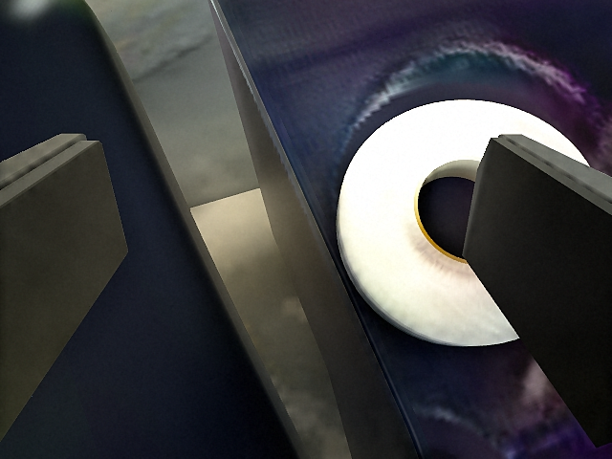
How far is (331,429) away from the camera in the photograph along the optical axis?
2.515 ft

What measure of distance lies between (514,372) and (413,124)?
0.10 m

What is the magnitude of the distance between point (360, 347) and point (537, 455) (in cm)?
8.5

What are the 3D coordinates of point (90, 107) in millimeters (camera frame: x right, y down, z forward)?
(-67, -38, 122)

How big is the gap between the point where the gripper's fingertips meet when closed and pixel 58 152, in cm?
3.9

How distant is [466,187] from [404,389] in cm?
8.2

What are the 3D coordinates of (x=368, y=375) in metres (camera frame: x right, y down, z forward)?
(0.033, 0.078, 0.210)

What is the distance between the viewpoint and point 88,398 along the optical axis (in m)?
0.10

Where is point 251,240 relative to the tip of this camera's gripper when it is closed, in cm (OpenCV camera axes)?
(-11.9, 3.0, 81.0)

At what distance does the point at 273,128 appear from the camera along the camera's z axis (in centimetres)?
17.3

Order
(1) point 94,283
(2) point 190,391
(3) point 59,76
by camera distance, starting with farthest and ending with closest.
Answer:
(3) point 59,76
(2) point 190,391
(1) point 94,283

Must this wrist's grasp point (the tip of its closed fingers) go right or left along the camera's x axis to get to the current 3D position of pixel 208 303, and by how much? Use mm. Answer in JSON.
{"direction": "left", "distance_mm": 24}

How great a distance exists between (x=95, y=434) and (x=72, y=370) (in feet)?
0.05

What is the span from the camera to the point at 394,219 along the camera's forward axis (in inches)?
5.45

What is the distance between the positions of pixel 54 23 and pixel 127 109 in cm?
4.1

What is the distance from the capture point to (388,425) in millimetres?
200

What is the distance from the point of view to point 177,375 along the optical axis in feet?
0.32

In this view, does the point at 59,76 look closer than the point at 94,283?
No

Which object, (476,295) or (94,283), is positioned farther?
(476,295)

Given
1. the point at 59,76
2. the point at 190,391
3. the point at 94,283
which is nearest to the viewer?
the point at 94,283

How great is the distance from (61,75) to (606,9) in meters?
0.24

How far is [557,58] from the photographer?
17.9 centimetres

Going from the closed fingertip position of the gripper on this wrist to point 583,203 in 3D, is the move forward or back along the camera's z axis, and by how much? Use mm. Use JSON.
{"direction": "back", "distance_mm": 27}

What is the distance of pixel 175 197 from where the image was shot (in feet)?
0.40

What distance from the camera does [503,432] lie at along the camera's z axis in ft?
0.43

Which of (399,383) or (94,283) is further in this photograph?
(399,383)

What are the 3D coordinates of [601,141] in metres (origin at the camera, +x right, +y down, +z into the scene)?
(0.124, -0.037, 0.166)
